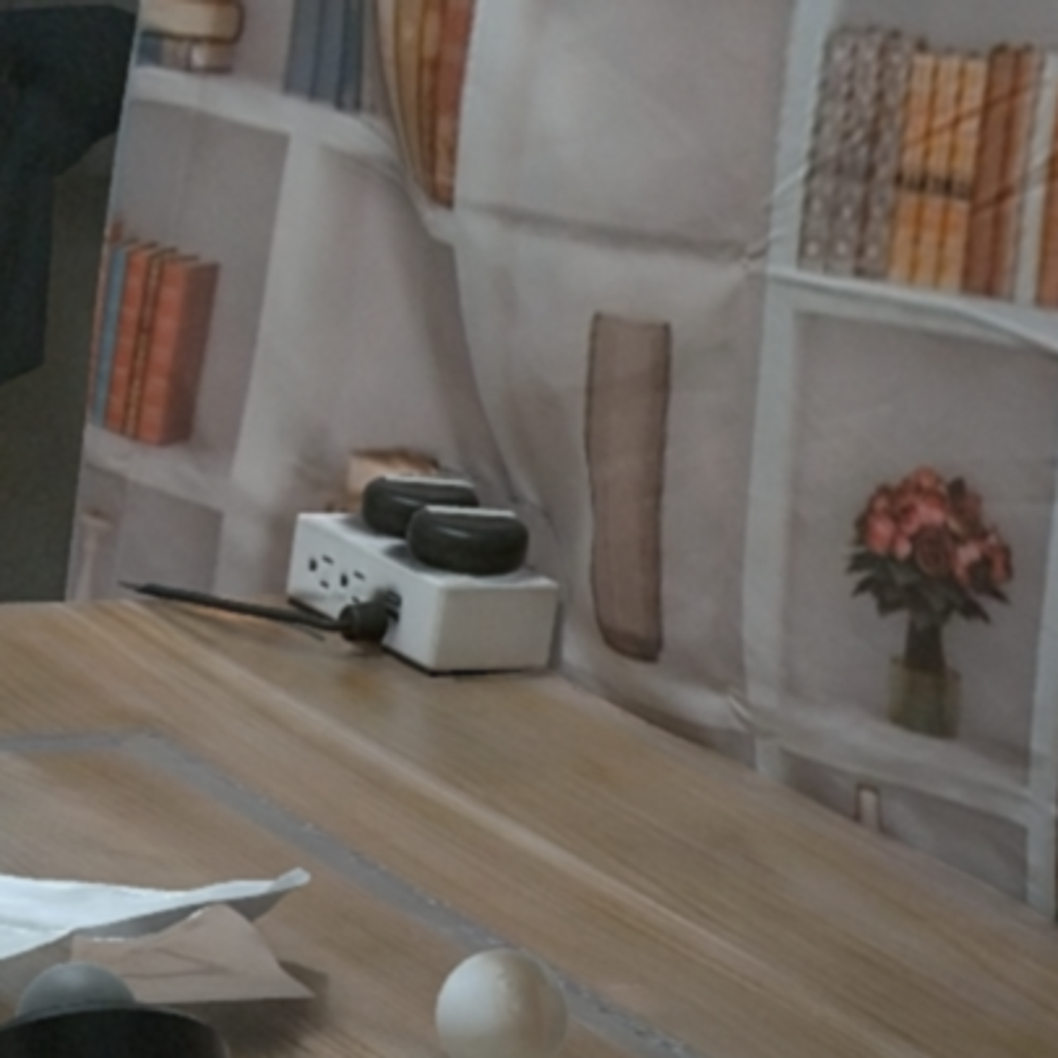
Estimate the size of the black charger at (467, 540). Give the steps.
Physical size ≈ 5.9 cm
Edges: (407, 540), (528, 540)
Size in the image = 528 − 407 = 121 px
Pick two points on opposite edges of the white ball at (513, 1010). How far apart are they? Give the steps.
Physical size ≈ 4.8 cm
Edges: (443, 1046), (562, 987)
Size in the image = √((562 − 443)² + (1046 − 987)²) = 133 px
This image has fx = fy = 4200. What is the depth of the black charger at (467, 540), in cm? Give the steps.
Distance from the camera = focal length × physical size / size in the image = 4200 × 5.9 / 121 = 204.8 cm
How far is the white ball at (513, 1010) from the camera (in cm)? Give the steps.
Distance from the camera = focal length × physical size / size in the image = 4200 × 4.8 / 133 = 151.6 cm
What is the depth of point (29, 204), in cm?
327.1
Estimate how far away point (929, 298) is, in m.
1.813
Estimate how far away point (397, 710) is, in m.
1.982
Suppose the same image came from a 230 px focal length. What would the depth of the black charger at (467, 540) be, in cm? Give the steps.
Distance from the camera = focal length × physical size / size in the image = 230 × 5.9 / 121 = 11.2 cm
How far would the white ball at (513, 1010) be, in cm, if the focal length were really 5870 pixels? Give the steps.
Distance from the camera = focal length × physical size / size in the image = 5870 × 4.8 / 133 = 211.8 cm
